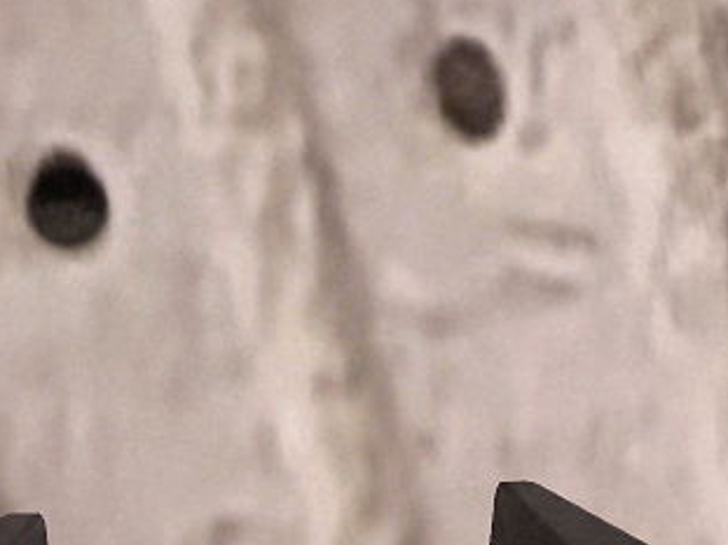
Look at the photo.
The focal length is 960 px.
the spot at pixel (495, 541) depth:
72 mm
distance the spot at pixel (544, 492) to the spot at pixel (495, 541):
7 mm
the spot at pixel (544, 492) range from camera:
68 mm
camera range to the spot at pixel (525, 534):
64 mm
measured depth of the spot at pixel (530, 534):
63 mm
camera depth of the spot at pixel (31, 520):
67 mm
